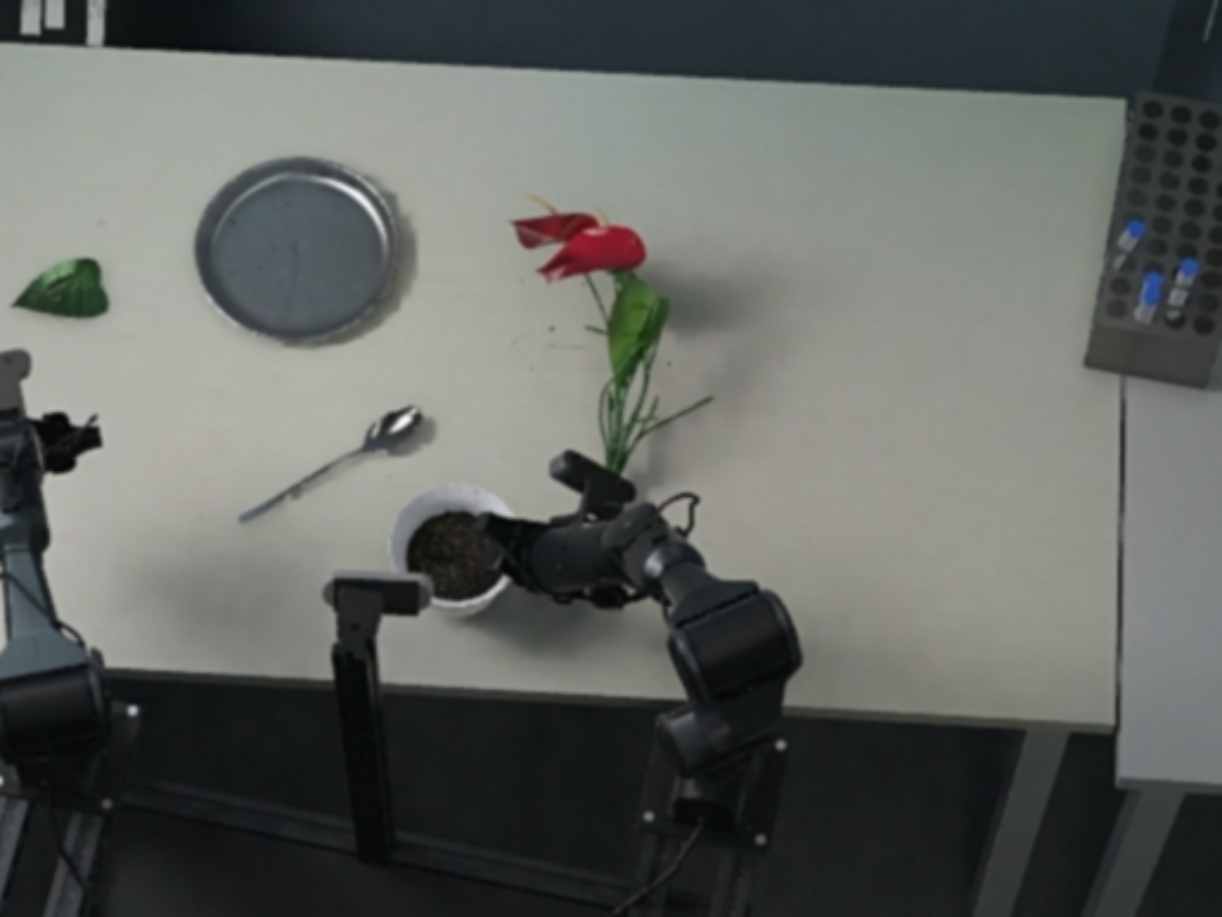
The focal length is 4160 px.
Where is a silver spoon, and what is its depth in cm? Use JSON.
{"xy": [394, 434], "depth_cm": 397.8}
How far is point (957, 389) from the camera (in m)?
3.988
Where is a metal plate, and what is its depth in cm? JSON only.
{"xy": [292, 266], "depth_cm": 405.2}
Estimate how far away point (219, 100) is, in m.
4.127
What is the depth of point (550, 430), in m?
3.980
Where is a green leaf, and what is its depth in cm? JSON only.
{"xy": [55, 297], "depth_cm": 403.2}
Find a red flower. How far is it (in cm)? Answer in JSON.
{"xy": [635, 321], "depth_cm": 392.1}
